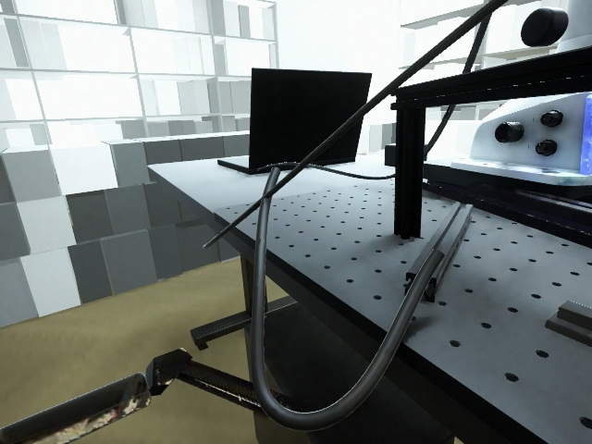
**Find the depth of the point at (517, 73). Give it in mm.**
Approximately 195 millimetres.

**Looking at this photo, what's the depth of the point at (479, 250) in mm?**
Approximately 308 millimetres.

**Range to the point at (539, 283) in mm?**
Approximately 246 millimetres.

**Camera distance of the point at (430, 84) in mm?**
Approximately 268 millimetres.

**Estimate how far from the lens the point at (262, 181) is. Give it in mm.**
Approximately 736 millimetres.

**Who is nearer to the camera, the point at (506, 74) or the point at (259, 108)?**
The point at (506, 74).

